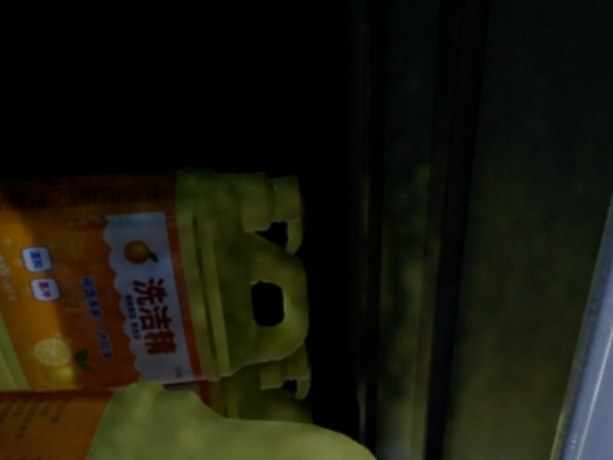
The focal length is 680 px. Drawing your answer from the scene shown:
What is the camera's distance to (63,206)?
39.4 centimetres

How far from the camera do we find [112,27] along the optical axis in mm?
516

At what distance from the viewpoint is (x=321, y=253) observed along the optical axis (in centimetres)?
63.4

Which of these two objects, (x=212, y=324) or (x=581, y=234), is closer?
(x=581, y=234)

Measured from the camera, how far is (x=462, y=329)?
0.273m

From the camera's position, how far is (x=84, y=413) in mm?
174

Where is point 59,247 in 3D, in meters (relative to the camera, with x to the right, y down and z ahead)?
(-0.137, 0.010, 0.391)

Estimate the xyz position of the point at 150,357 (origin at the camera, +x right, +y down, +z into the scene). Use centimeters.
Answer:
(-9.8, 8.1, 43.5)

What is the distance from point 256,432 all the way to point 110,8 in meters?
0.422

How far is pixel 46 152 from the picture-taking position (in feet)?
1.838

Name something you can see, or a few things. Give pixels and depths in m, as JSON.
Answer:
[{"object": "yellow jug", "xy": [61, 303], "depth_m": 0.407}]

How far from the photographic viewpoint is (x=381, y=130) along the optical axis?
1.335 ft

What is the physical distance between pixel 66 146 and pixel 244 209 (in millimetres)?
222

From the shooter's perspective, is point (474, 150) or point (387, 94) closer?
point (474, 150)

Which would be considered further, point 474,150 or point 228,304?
point 228,304

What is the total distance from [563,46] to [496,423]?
13.6 cm

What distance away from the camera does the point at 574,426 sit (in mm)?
140

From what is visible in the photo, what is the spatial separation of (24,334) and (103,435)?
27.7 cm
